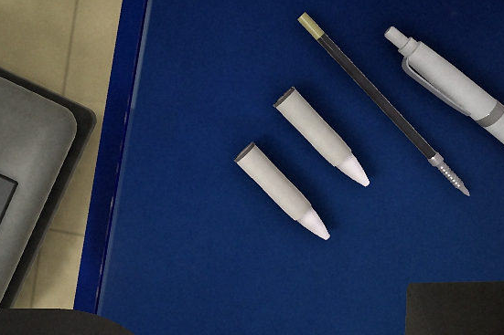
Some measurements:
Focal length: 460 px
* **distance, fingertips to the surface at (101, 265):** 12.5 cm
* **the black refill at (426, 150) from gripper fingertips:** 14.4 cm
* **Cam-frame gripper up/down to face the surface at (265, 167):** Up
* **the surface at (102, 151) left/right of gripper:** Left
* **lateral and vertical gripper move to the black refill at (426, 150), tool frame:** Right: 9.5 cm, then up: 2.7 cm
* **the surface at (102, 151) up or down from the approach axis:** Up
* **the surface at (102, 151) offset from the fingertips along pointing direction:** 10.9 cm
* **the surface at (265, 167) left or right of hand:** Right
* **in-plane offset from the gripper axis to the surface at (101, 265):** Left: 5.0 cm, then down: 2.7 cm
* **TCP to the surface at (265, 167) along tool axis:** 9.8 cm
